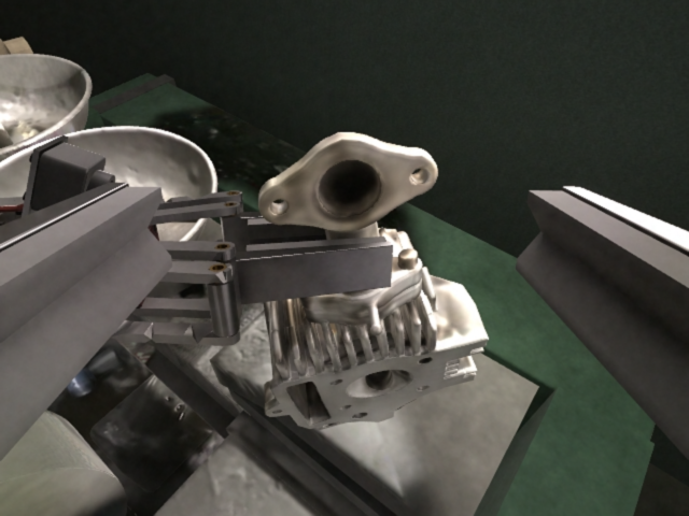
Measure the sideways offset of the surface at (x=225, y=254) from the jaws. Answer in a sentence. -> Seen from the wrist camera, the surface at (x=225, y=254) is offset from the fingertips by 46mm left.
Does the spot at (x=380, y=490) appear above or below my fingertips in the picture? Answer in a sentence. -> In the picture, the spot at (x=380, y=490) is below the fingertips.
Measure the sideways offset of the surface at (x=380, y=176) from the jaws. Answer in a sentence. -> Seen from the wrist camera, the surface at (x=380, y=176) is offset from the fingertips by 13mm right.
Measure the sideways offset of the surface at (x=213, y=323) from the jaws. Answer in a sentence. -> Seen from the wrist camera, the surface at (x=213, y=323) is offset from the fingertips by 48mm left.
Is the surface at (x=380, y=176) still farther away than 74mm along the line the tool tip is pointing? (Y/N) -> N
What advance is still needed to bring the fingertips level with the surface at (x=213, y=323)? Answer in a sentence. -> Only counting the approach direction, the surface at (x=213, y=323) is forward of the fingertip plane by 30mm.
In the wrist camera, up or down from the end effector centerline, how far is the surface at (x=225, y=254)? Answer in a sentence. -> The gripper's vertical error to the surface at (x=225, y=254), expressed in its own frame, is 31mm down.
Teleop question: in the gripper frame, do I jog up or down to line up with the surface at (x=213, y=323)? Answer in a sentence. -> To aim directly at the surface at (x=213, y=323), the end effector must shift, in its own frame, down.
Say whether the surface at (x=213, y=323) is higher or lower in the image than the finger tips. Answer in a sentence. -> The surface at (x=213, y=323) is lower in the image.
